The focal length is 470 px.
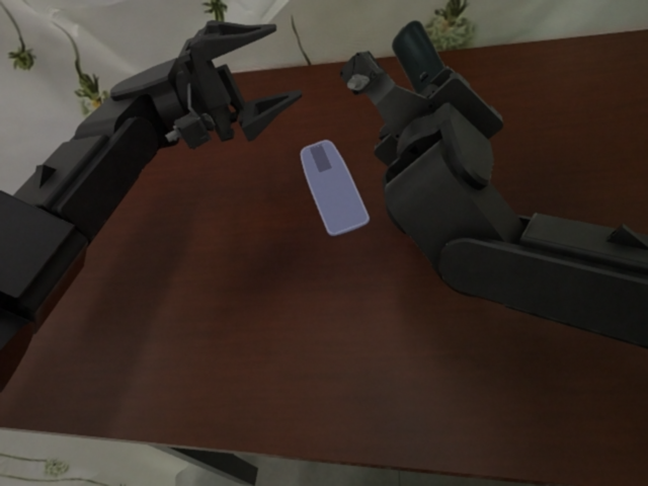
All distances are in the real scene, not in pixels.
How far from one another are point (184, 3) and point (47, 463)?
0.737 meters

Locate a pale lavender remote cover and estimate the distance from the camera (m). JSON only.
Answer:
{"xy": [324, 164], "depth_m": 0.636}

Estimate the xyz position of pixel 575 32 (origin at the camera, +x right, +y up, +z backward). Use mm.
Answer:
(369, 308, -684)

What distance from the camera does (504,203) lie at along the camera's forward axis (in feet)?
1.198

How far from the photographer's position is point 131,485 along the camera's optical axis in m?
0.939

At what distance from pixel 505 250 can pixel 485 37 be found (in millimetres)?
525

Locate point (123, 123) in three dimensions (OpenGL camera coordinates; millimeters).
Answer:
(-206, 123, -478)

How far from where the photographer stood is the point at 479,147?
368 millimetres

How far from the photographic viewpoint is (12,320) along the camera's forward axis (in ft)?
1.154

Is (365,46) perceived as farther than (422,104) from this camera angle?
Yes

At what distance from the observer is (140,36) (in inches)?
29.46

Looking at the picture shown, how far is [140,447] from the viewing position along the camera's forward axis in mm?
963

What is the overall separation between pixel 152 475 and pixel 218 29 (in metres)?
0.952

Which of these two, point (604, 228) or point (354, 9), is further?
point (354, 9)

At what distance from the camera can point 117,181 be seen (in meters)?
0.455

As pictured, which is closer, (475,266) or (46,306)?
(475,266)

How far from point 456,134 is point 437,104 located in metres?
0.067

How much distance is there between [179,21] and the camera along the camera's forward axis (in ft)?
2.360
